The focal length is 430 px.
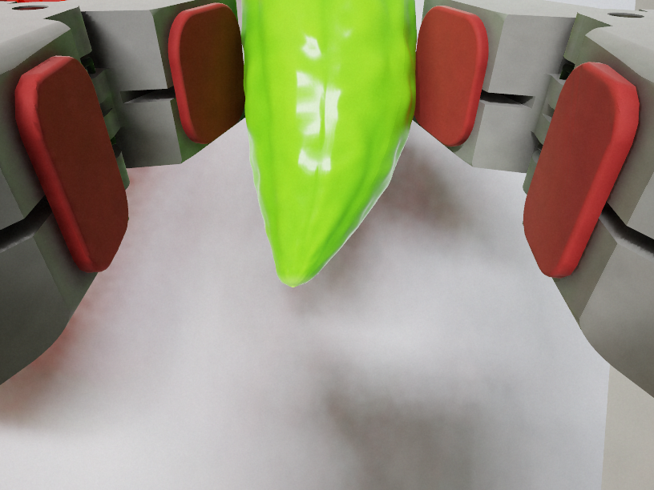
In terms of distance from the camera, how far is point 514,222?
21.1 cm

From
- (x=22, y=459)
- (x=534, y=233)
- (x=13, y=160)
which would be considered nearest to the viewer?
(x=13, y=160)

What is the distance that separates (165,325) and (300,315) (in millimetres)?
63

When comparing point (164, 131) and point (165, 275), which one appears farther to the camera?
point (165, 275)

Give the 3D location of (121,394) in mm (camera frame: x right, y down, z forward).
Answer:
(-95, 69, 199)

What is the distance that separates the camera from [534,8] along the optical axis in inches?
3.74

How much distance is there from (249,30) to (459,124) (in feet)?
0.200

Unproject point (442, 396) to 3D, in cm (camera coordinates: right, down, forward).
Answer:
(5.4, 7.1, 20.3)

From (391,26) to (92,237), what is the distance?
8.5 cm

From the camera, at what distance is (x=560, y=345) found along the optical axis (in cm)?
20.7

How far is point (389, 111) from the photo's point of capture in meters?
0.107

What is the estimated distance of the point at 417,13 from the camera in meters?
0.220

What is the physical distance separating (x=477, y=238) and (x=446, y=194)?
2.6 centimetres

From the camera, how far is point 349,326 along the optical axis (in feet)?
0.671

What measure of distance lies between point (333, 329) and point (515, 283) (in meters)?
0.091

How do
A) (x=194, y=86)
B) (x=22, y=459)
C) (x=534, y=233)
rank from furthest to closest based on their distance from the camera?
(x=22, y=459), (x=194, y=86), (x=534, y=233)

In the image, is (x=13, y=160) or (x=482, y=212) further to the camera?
(x=482, y=212)

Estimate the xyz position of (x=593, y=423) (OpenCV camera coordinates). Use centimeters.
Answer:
(12.6, 8.4, 20.4)

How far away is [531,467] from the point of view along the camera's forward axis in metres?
0.201

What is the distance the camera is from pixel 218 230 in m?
0.207

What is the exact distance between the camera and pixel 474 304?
207mm

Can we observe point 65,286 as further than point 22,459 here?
No

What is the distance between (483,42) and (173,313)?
0.170m
